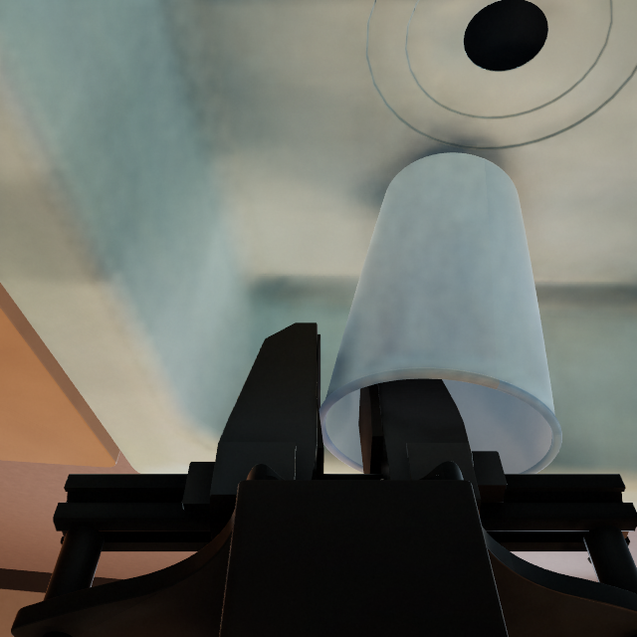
Prompt: the depth at pixel 531,125? Answer in a sentence.
Response: The camera is 17.6cm from pixel 531,125.

Prompt: Estimate the camera's range to pixel 283,152. Tell me briefly.
Response: Close to 19.1cm.

Prompt: Is pixel 561,155 nearer than 30cm to the camera or not?
Response: yes

Prompt: Ranking pixel 428,137 and pixel 352,472 by distance from the camera, which comes out farther? Answer in a sentence.
Response: That would be pixel 352,472.

Prompt: Estimate depth: pixel 231,31. Tell me briefly.
Response: About 16.3cm from the camera.

